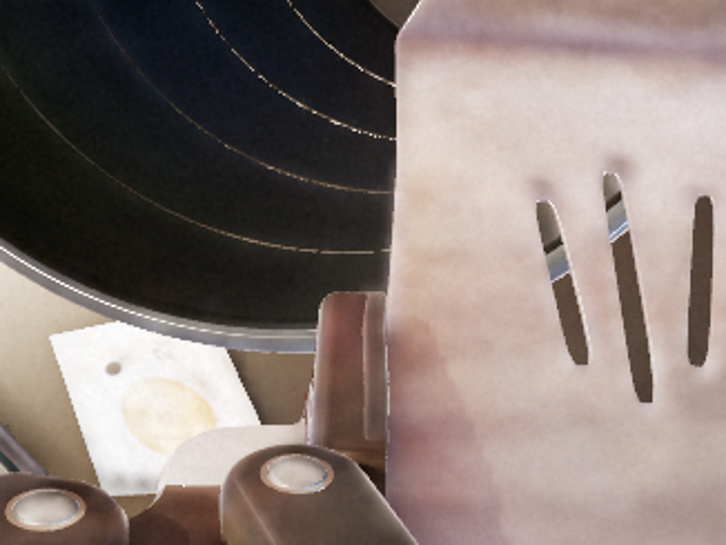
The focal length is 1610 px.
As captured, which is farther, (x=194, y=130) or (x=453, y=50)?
(x=194, y=130)

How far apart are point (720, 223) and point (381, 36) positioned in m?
0.465

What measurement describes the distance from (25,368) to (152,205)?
299mm

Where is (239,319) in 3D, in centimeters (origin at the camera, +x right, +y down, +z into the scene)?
(-3.1, 1.2, 40.5)

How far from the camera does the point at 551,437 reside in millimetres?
156

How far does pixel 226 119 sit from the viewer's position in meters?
0.528

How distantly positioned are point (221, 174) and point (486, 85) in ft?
0.952

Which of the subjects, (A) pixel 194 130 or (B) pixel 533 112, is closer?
(B) pixel 533 112

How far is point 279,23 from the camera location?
23.58 inches

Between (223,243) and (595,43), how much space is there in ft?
0.799

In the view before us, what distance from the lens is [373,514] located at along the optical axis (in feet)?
0.392

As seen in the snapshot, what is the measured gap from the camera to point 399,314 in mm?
171

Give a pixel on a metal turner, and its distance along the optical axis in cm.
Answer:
[582,490], 15.1 cm

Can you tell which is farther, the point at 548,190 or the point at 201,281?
the point at 201,281

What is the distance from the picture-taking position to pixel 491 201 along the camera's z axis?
189 millimetres

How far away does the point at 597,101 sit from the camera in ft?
0.684

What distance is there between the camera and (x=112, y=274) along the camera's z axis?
42.1cm

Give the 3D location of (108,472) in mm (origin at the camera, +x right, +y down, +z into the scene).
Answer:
(-116, 91, 732)
